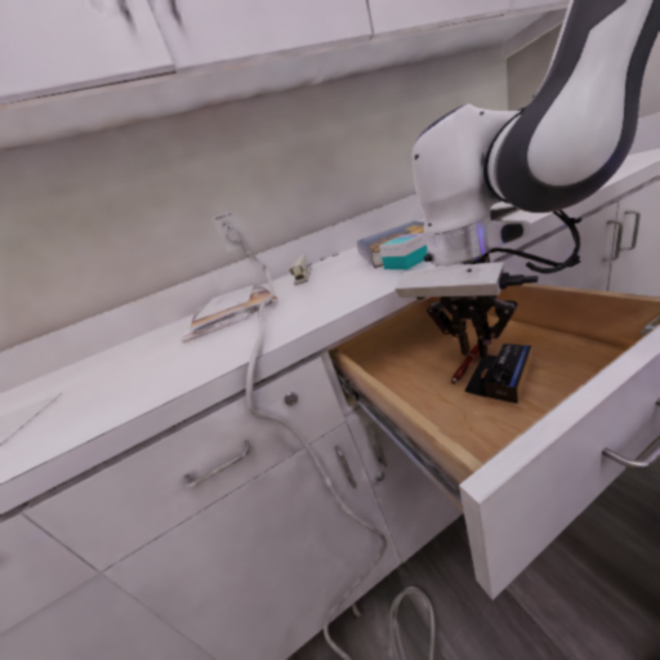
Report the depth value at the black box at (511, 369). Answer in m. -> 0.402
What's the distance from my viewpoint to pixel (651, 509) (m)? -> 0.767
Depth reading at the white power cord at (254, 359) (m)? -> 0.403
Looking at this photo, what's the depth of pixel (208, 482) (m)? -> 0.443
